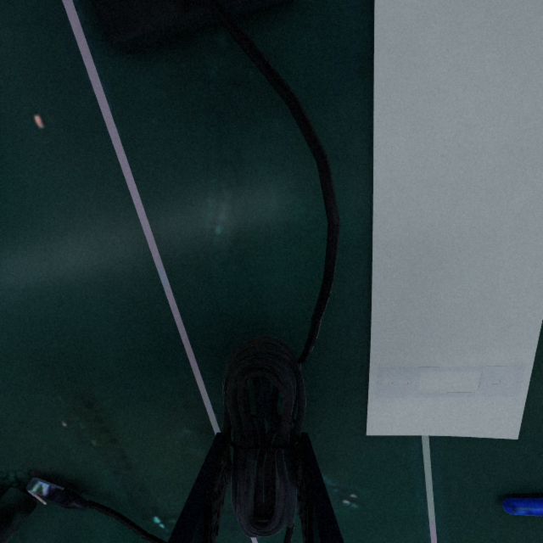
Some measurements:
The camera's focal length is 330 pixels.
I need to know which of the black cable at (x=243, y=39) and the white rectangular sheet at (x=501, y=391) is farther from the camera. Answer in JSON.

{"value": "white rectangular sheet"}

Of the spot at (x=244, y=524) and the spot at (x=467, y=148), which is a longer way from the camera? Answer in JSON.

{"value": "spot at (x=244, y=524)"}

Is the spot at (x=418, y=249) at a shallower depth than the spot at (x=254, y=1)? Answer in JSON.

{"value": false}

